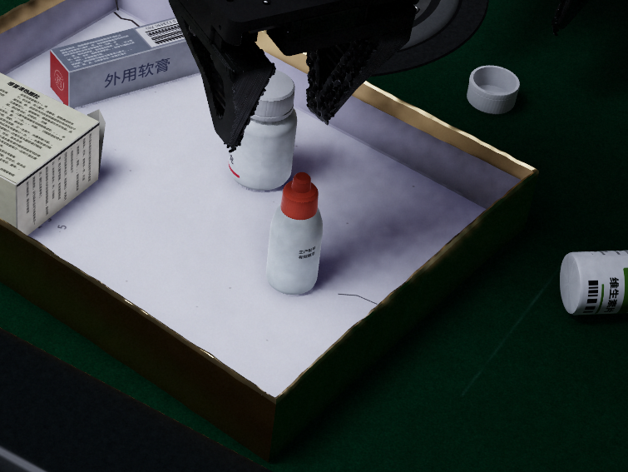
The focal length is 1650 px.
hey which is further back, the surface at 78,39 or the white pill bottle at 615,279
surface at 78,39
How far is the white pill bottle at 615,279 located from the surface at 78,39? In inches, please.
14.6
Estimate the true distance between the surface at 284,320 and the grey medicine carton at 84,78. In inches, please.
8.2
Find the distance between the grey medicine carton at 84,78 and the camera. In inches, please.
37.6
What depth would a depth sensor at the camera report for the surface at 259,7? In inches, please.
28.5
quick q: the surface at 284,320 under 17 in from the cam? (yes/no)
No
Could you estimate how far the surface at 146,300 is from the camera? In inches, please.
33.5
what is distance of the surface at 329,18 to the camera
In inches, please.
29.1
